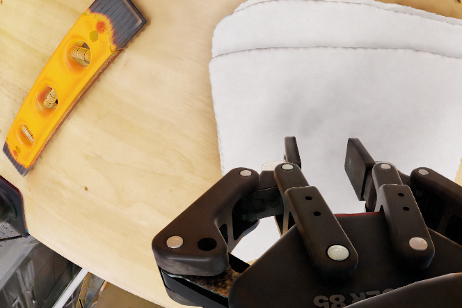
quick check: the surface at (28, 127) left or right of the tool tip Left.
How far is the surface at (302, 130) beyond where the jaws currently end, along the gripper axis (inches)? About 1.2in.
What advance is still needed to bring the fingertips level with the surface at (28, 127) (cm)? About 3.1cm.
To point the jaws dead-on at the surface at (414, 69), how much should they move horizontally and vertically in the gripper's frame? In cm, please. Right by 7.1cm and up by 4.8cm.
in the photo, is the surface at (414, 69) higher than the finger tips Yes.
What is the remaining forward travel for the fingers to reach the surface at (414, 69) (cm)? About 2.9cm.
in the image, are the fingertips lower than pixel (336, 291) No.
